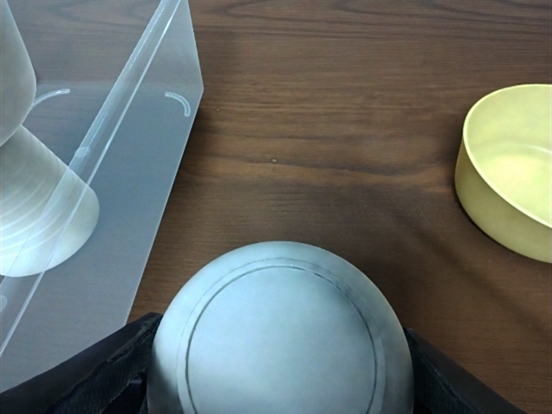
am i right that the spot at (x=232, y=21) is further from camera than the spot at (x=324, y=185)
True or false?
true
Is it the spot at (x=167, y=202) or the spot at (x=43, y=162) that's farther from the camera? Tell me briefly.
The spot at (x=167, y=202), I'd say.
Of the two, the spot at (x=210, y=189) and the spot at (x=5, y=90), which is closest to the camera? Tell me briefly.
Going with the spot at (x=5, y=90).
